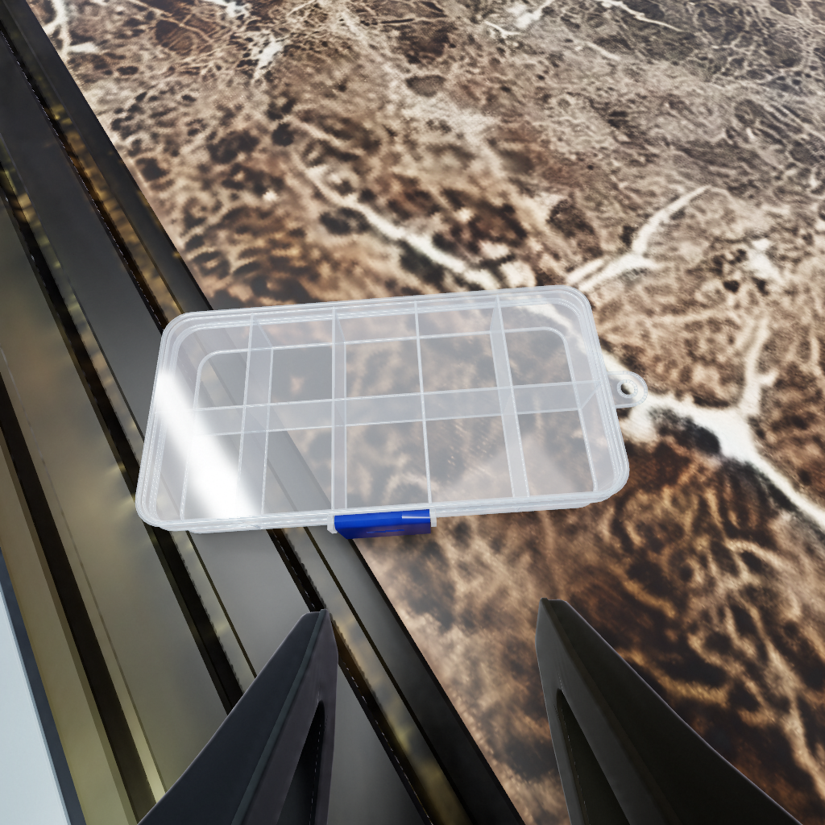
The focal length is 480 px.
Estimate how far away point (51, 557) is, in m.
0.148
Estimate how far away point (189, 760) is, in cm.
12.1
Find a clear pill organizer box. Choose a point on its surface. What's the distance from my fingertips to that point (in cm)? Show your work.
Where the fingertips would meet: at (434, 626), depth ≈ 9.6 cm
Clear pill organizer box: at (393, 408), depth ≈ 13.1 cm
Forward = object depth − fingertip depth = 13.1 − 9.6 = 3.5 cm
Right of the fingertips ≈ -1.0 cm
Down from the fingertips ≈ -4.4 cm
Distance = √(forward² + right² + down²) = √(3.5² + (-1.0)² + (-4.4)²) = 5.7 cm
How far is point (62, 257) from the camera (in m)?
0.185
